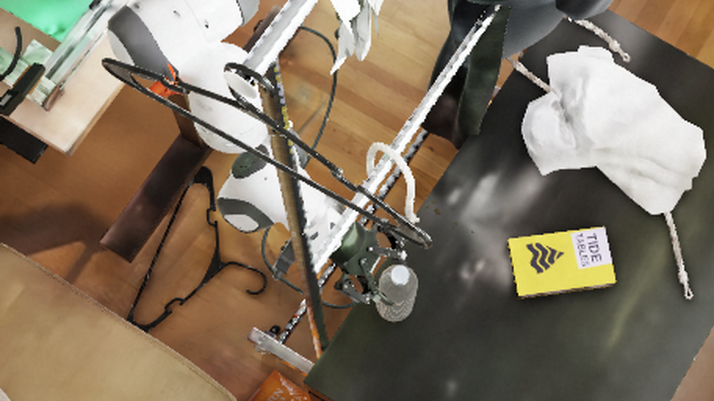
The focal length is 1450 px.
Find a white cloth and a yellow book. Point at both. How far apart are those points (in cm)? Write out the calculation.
White cloth: at (594, 119), depth ≈ 262.1 cm
Yellow book: at (539, 270), depth ≈ 255.2 cm
Gap in the image plane ≈ 28.8 cm
Depth gap = 262.1 − 255.2 = 6.9 cm
Distance = √(gap in the image plane² + depth gap²) = √(28.8² + 6.9²) = 29.6 cm
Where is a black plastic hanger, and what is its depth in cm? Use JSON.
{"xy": [115, 66], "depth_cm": 157.6}
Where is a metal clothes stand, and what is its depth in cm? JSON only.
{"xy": [279, 339], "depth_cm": 284.5}
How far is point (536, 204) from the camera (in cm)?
261.4
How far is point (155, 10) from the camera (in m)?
1.96
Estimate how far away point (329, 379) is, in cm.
248.7
